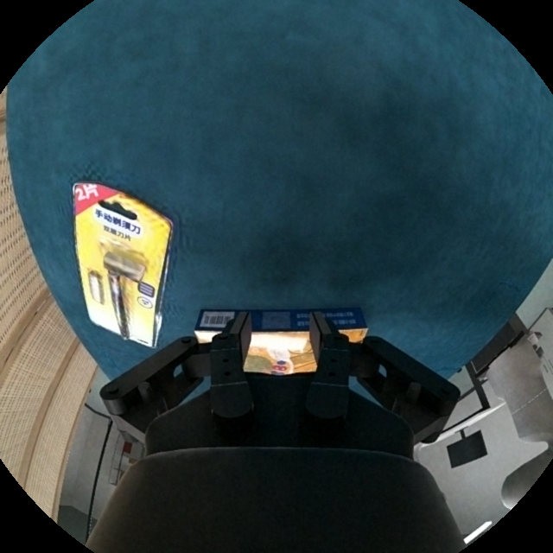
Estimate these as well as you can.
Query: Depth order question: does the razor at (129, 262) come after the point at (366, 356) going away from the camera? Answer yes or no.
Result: yes
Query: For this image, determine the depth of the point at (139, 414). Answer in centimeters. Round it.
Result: 6 cm
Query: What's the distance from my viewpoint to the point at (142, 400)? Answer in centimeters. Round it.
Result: 7 cm
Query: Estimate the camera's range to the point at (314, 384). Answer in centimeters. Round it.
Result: 6 cm
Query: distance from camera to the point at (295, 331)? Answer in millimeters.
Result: 185 mm
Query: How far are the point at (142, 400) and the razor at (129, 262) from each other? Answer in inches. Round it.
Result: 5 in
